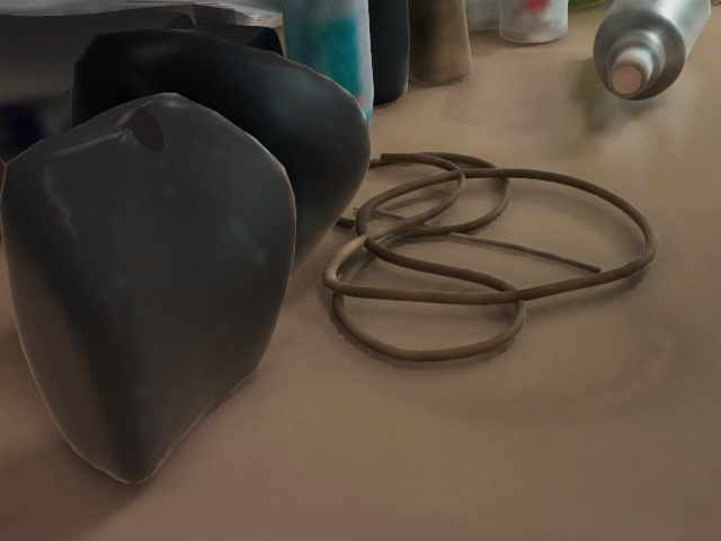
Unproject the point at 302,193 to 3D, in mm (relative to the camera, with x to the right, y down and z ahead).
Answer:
(-17, -23, 248)

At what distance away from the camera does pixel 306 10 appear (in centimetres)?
35.5

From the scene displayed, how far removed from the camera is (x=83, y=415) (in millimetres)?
195

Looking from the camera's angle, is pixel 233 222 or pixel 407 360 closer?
pixel 233 222

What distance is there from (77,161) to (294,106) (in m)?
0.09

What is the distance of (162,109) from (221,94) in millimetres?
54

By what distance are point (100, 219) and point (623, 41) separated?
277 millimetres

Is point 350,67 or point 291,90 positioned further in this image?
point 350,67

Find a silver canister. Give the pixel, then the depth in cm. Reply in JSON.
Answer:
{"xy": [630, 51], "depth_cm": 36.3}

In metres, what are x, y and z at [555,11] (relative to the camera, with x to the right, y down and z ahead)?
(0.110, -0.145, 0.476)

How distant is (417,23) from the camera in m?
0.43

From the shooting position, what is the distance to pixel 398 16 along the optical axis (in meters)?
0.40

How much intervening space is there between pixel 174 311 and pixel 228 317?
2.6cm

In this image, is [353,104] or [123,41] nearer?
[123,41]

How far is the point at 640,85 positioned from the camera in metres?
0.36

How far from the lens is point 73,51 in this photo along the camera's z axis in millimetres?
420

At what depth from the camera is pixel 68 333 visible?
17.3 cm

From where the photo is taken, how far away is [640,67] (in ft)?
1.16
